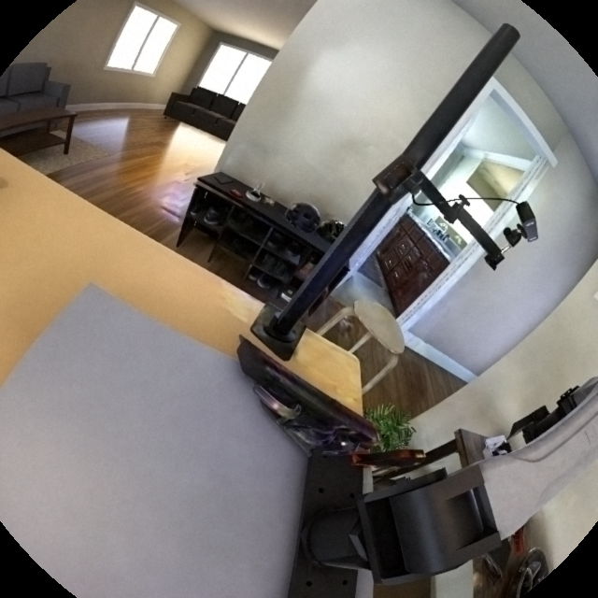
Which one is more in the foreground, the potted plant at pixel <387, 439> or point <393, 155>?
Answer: The potted plant at pixel <387, 439> is in front.
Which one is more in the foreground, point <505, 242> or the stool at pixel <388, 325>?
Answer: The stool at pixel <388, 325> is in front.
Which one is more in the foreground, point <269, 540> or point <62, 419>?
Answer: Point <62, 419> is in front.
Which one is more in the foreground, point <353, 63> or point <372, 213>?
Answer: Point <372, 213> is in front.
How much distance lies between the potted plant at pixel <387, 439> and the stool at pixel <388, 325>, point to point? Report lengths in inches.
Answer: That's roughly 23.5 inches.
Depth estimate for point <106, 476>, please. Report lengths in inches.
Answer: Maybe 5.0 inches.
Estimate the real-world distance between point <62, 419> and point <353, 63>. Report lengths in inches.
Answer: About 72.0 inches.
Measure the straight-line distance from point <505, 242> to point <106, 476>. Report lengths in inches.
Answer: Around 90.8 inches, point to point.
